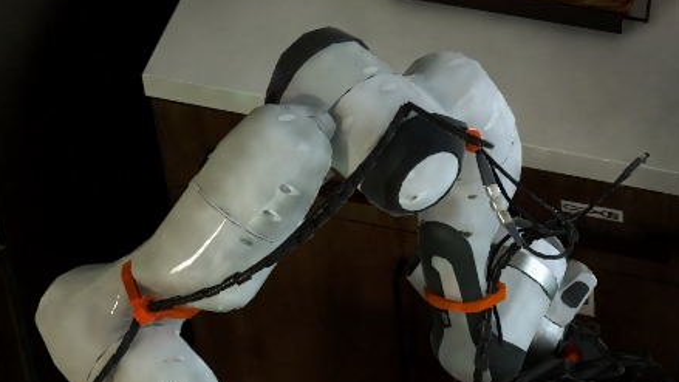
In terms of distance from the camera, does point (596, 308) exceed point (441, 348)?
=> Yes
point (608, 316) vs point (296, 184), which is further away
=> Point (608, 316)
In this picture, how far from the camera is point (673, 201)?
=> About 3.68 metres
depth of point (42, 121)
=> About 3.89 metres
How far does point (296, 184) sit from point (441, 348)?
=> About 0.42 metres
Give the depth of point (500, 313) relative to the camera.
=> About 3.34 metres
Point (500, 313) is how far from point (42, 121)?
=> About 0.79 metres
